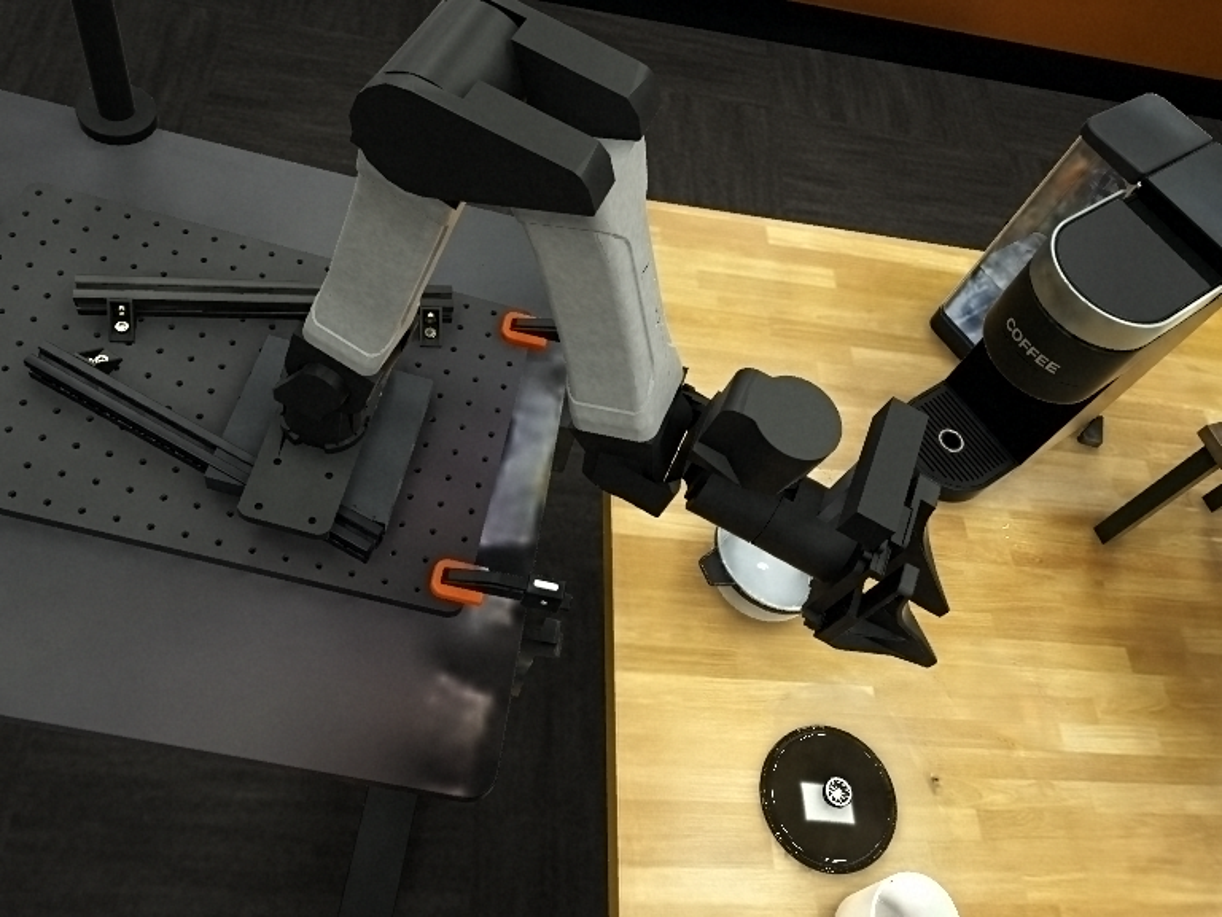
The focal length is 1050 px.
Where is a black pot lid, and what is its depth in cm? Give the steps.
Position in the image: (810, 796)
Endpoints: (773, 745), (882, 854)
Apparent size = √((882 − 773)² + (854 − 745)²) = 154 px
Actual size ≈ 12.5 cm
Depth = focal length × actual size ÷ apparent size = 1050 × 12.5 ÷ 154 = 85.2 cm
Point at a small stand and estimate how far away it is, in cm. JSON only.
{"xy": [1130, 510], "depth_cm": 106.6}
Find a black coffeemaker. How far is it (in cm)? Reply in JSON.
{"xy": [1135, 300], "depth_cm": 84.4}
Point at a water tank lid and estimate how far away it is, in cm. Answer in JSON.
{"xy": [1163, 137], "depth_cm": 96.7}
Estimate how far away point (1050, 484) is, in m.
1.135
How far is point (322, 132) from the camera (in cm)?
210.7
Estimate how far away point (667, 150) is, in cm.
230.7
